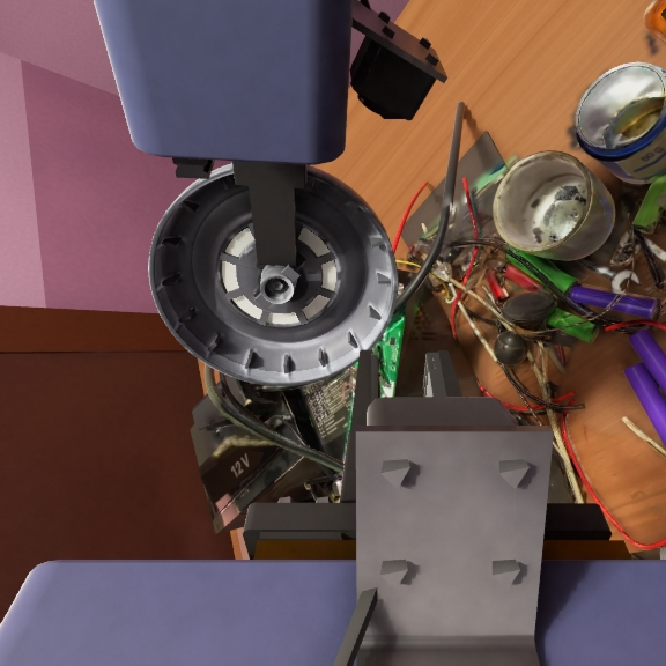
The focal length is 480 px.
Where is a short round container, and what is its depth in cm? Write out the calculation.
Position in the image: (623, 131)
Edge pixels: (602, 75), (664, 171)
Size in the image = sqrt((664 - 602)^2 + (171 - 75)^2) = 114 px
Physical size ≈ 8.8 cm
Distance = focal length * physical size / size in the image = 480 * 8.8 / 114 = 37.1 cm
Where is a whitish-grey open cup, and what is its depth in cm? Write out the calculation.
Position in the image: (581, 207)
Edge pixels: (511, 168), (594, 252)
Size in the image = sqrt((594 - 511)^2 + (252 - 168)^2) = 118 px
Physical size ≈ 10.0 cm
Distance = focal length * physical size / size in the image = 480 * 10.0 / 118 = 40.7 cm
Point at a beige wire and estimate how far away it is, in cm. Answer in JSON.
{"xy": [643, 437], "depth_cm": 38.7}
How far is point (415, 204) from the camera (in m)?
0.551
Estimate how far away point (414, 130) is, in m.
0.554
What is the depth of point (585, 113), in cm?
34.6
